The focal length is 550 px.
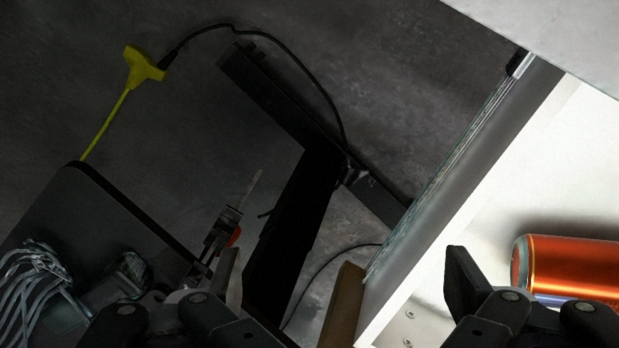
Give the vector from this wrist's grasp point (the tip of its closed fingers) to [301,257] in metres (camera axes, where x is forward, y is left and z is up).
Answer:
(0.687, 0.026, -0.103)

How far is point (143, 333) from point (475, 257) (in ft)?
1.521

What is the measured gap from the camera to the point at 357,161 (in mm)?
1249

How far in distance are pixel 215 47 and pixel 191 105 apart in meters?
0.168

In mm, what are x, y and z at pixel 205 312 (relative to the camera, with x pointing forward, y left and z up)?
(149, 28, -38)

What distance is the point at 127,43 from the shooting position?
52.03 inches

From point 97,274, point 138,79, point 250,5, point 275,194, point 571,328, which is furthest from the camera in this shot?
point 275,194

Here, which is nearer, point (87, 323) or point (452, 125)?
point (87, 323)

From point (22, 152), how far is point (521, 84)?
1.481 metres

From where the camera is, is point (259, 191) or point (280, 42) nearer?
point (280, 42)

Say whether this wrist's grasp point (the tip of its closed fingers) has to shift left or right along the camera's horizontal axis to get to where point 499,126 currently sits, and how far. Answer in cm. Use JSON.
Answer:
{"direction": "right", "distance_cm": 14.1}

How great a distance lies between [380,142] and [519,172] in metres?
0.793

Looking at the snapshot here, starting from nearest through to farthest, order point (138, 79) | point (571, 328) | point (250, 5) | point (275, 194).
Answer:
point (571, 328)
point (250, 5)
point (138, 79)
point (275, 194)

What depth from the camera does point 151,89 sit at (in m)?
1.366

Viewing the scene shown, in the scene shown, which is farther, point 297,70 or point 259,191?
point 259,191

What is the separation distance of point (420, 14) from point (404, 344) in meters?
0.793

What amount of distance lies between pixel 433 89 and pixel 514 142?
0.836 metres

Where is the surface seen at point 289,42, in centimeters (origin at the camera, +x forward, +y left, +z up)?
(123.1, 4.4, 29.5)

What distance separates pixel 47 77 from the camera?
141.9 centimetres

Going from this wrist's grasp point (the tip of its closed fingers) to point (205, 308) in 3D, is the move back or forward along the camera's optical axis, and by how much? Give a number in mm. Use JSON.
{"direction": "back", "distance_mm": 61}

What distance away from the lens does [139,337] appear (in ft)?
0.479

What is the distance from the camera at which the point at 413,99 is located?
122.9cm

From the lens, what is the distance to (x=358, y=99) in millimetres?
1258

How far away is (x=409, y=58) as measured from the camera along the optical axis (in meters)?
1.188

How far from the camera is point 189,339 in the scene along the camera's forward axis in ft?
0.500

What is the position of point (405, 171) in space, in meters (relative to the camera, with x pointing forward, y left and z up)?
(1.315, -0.231, 0.007)

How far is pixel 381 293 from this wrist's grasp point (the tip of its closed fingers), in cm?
32.7
